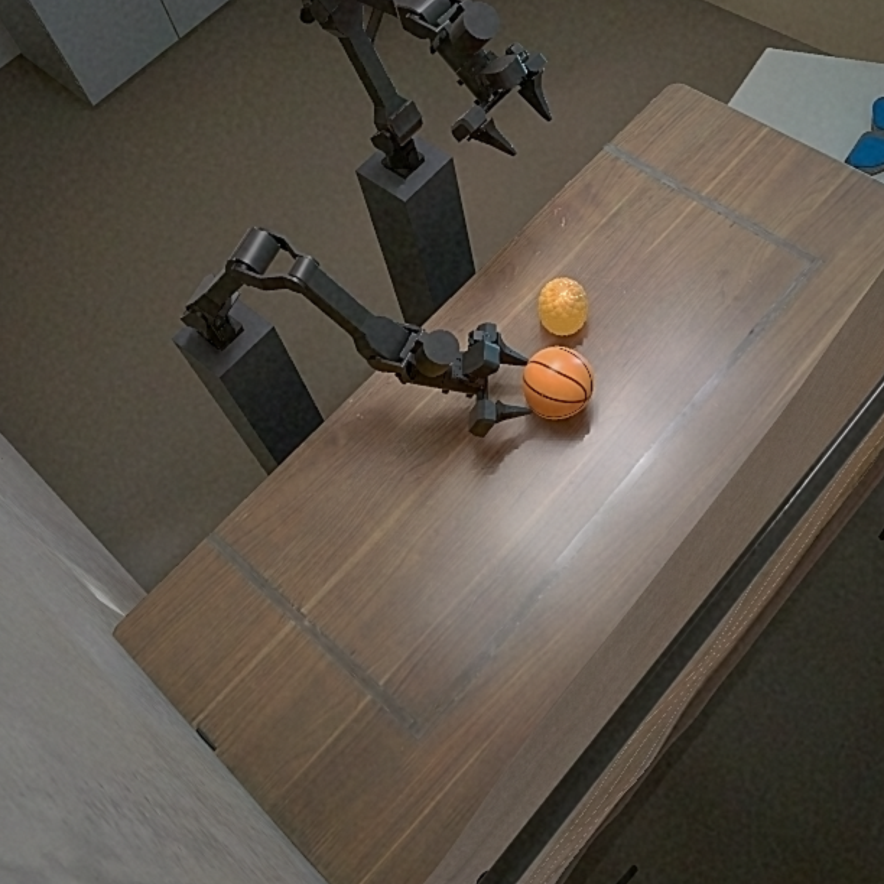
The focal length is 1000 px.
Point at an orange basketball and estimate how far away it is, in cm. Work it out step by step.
Pixel: (546, 387)
Endpoints: (558, 347), (558, 418)
Apparent span = 418 - 347 = 71 px
Actual span: about 11.5 cm
Depth = focal length * actual span / apparent span = 1000 * 11.5 / 71 = 162.0 cm
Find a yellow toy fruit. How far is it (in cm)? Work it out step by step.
Pixel: (561, 309)
Endpoints: (562, 278), (562, 335)
Apparent span = 335 - 278 = 57 px
Actual span: about 9.8 cm
Depth = focal length * actual span / apparent span = 1000 * 9.8 / 57 = 171.9 cm
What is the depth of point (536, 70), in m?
1.586
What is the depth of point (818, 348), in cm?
166.1
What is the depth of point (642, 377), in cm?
168.5
